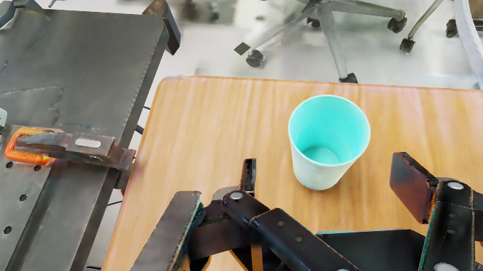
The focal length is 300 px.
Input: How much is the width of the teal cup near (319, 160) (centimetres)?
Output: 6.6
Input: Camera distance of the teal cup near (319, 160) (centimetres)?
Output: 23.9
Input: How far off is the clamp near (88, 143) from whoever took this picture (centimetres)?
Output: 21.3
